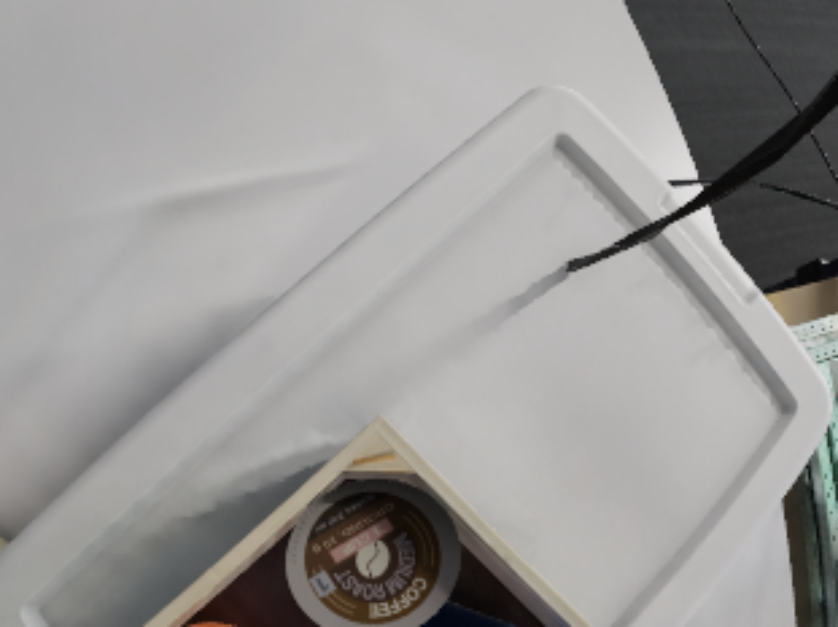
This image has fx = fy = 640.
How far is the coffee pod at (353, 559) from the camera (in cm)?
18.3
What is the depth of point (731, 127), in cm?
161.6
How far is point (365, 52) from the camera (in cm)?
39.5
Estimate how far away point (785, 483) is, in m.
0.22
